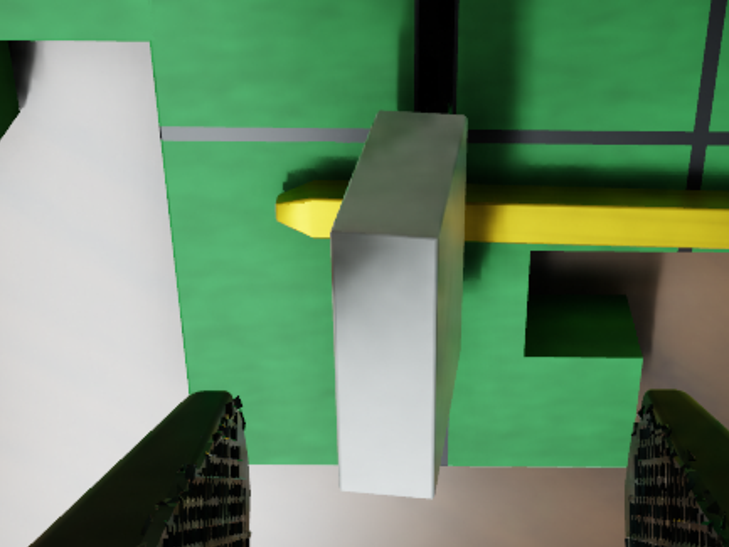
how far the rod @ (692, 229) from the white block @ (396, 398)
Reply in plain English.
The distance is about 4.1 cm.

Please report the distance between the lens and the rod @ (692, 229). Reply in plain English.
12.9 cm, roughly.

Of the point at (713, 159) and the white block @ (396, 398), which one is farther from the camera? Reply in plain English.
Looks like the point at (713, 159).

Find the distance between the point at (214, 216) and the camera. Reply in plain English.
The depth is 13.6 cm.

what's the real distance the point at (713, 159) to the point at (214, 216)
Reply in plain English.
It comes to 5.4 cm.

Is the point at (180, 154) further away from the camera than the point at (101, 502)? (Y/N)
Y

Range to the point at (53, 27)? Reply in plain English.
The point at (53, 27) sits about 12.6 cm away.

